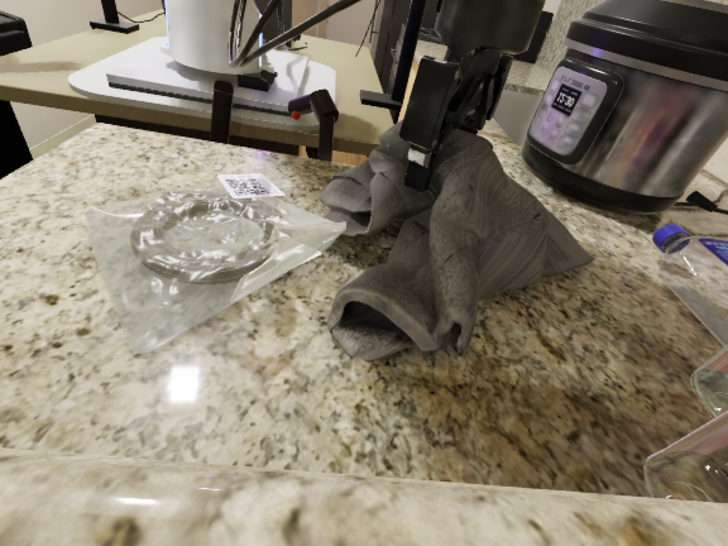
What's the distance from my viewpoint to the grey towel at pixel (494, 221) (cm)? Answer in a sentence.
In camera coordinates, the grey towel at pixel (494, 221) has a depth of 30.7 centimeters.
How far are the clear plastic bag at pixel (191, 259) and the surface at (442, 511) from each other (cm)? Answer in a sentence.
Measured in 3D, the distance from the clear plastic bag at pixel (191, 259) to the surface at (442, 511) is 25.5 centimeters.
Give me the range from the camera to the pressure cooker at pixel (619, 127). Use cm. Answer in a sentence.
The pressure cooker at pixel (619, 127) lies at roughly 48.8 centimeters from the camera.
does the cooker lid at pixel (684, 47) exceed 30 centimeters in distance from the camera
yes
whether the clear plastic bag at pixel (191, 259) is farther from the viewer than the surface at (91, 331)
yes
I'd like the distance from the camera to the surface at (416, 358). Use cm. Answer in a sentence.
The surface at (416, 358) sits 27.5 centimeters from the camera.
The surface at (1, 459) — depth (cm)? Answer in a sentence.
Relative to the camera, the surface at (1, 459) sits at a depth of 8.5 centimeters.
What depth would a depth sensor at the camera report for the surface at (442, 511) (cm)? Answer in a sentence.
The image puts the surface at (442, 511) at a depth of 9.1 centimeters.
